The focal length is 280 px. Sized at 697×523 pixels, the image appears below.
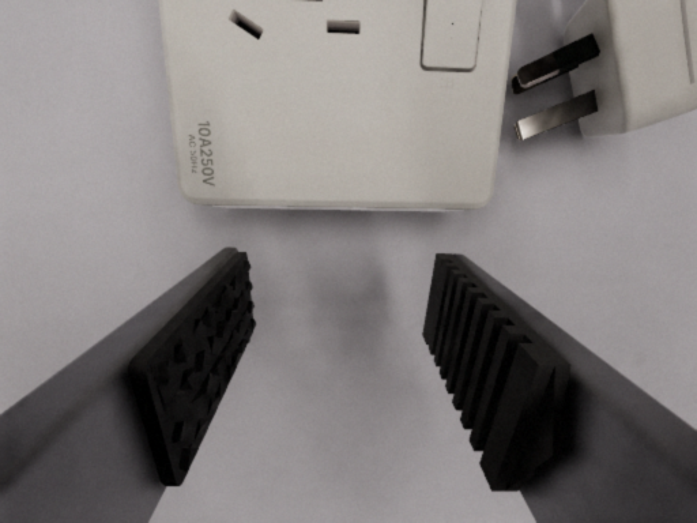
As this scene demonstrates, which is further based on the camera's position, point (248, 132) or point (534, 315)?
point (248, 132)

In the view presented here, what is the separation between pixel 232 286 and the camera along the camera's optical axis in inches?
2.18

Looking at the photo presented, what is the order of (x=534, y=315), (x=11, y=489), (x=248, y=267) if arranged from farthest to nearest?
1. (x=248, y=267)
2. (x=534, y=315)
3. (x=11, y=489)

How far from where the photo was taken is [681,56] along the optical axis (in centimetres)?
6.3

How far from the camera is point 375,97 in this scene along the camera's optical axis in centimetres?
7.2

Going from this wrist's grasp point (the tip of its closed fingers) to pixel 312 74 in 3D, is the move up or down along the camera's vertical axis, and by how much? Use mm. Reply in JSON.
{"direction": "up", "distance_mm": 55}

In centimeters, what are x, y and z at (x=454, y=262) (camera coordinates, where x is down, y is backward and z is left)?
(0.0, -6.3, -2.4)

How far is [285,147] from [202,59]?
2.8 cm

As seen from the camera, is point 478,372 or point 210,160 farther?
point 210,160

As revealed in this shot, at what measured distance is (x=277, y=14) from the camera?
0.221ft

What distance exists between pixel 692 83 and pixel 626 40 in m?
0.017

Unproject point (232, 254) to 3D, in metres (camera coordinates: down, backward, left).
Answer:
(-0.002, -0.064, 0.026)

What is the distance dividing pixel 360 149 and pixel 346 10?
0.032m

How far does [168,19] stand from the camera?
6.7cm

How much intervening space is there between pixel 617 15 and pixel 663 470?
0.091m

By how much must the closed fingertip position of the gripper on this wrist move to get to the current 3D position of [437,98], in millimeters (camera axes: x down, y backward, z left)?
(-51, -1, -24)

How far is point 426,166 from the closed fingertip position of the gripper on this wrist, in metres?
0.041

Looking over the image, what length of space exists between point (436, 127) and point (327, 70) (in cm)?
3.1

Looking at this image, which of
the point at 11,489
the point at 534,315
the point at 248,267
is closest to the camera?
the point at 11,489

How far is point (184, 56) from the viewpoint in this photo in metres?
0.068

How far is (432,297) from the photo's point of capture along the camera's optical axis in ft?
0.231

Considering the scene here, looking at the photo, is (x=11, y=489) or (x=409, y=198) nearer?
(x=11, y=489)

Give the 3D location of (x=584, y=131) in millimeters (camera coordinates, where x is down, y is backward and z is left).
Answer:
(-44, -95, -80)

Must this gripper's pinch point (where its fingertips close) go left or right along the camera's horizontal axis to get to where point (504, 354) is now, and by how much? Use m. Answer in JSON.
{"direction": "right", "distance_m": 0.023}

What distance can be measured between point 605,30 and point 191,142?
0.348ft

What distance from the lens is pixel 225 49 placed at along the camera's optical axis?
68mm

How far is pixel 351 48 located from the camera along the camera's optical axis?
7.0 cm
